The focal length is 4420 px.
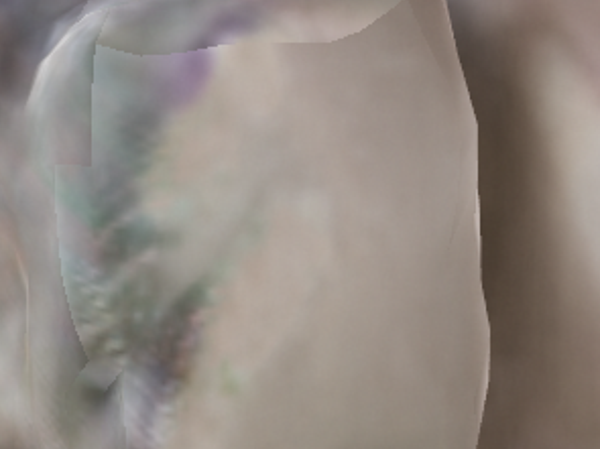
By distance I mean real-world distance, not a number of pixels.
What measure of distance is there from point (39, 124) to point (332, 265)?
0.053m

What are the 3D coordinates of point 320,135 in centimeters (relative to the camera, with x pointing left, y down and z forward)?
(-0.3, -1.4, 70.8)

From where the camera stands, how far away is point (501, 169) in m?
0.765

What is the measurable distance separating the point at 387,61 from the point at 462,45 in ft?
0.168

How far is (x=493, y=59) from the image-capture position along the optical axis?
2.491ft

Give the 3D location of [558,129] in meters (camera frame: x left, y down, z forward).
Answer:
(-0.043, -0.016, 0.743)

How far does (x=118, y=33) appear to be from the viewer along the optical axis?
0.708m

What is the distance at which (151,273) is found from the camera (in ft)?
2.330

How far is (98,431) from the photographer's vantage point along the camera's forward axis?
73.0 centimetres

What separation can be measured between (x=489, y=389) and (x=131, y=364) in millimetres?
91

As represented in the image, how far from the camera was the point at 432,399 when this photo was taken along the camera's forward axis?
0.737 m

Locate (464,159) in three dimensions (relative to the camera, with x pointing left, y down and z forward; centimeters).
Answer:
(-2.7, -1.1, 73.5)

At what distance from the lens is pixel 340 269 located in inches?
28.06

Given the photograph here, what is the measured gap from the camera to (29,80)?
726mm

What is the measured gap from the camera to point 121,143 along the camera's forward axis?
70.5 cm
